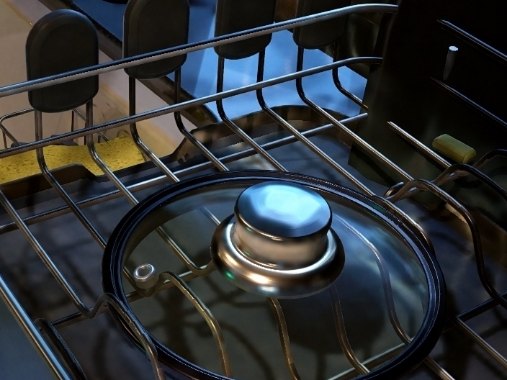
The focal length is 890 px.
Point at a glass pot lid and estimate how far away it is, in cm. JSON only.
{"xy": [253, 332], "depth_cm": 35.6}
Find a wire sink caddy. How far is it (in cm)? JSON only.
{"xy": [16, 142], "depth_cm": 72.7}
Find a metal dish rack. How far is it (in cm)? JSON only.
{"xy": [500, 309], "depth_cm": 49.3}
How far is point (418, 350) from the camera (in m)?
0.362
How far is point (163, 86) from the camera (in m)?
0.691
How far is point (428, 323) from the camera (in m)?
0.379
